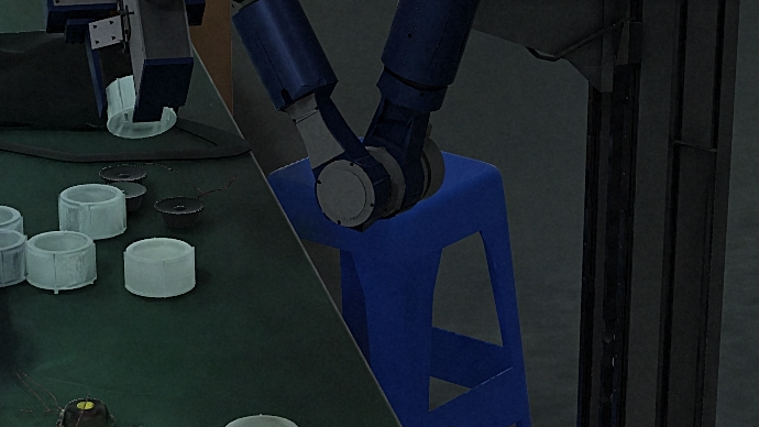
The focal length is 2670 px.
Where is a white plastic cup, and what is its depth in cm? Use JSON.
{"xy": [62, 258], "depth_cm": 255.5}
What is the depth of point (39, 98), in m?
3.012
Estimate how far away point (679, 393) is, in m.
2.851
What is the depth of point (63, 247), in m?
2.614
